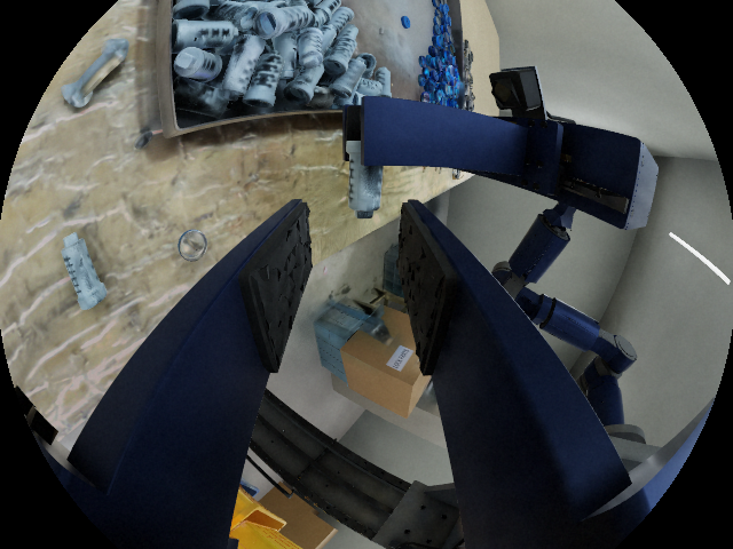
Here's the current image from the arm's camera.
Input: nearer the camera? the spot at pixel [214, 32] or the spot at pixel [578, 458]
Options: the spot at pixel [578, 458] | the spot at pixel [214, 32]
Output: the spot at pixel [578, 458]
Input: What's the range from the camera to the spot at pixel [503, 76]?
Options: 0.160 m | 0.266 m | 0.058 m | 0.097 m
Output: 0.097 m
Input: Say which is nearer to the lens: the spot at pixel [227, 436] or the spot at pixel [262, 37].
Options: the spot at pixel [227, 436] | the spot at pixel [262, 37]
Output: the spot at pixel [227, 436]
